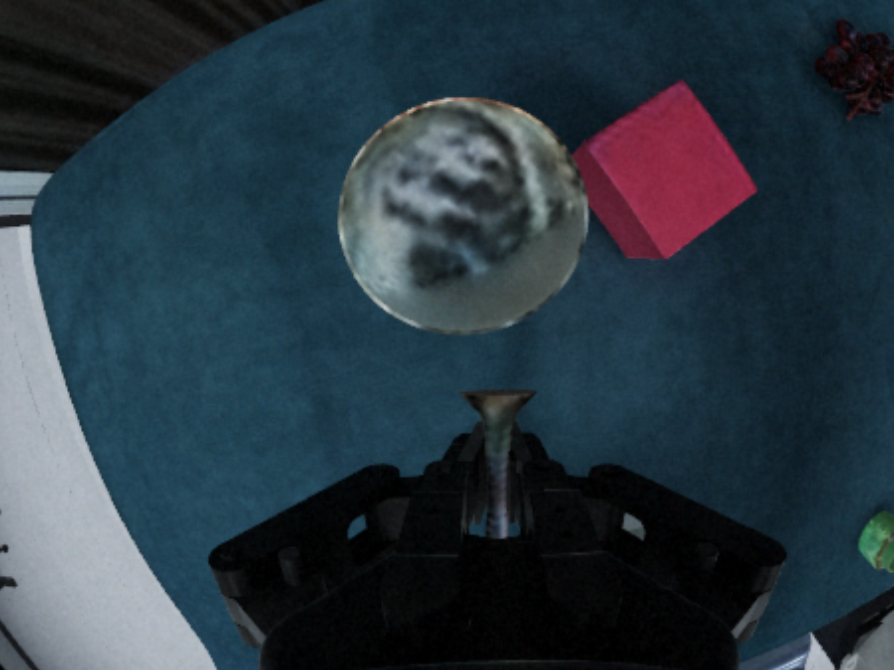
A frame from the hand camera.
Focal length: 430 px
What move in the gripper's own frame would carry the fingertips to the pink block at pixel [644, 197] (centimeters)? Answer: 7.3 centimetres right, 10.3 centimetres up and 6.2 centimetres forward.
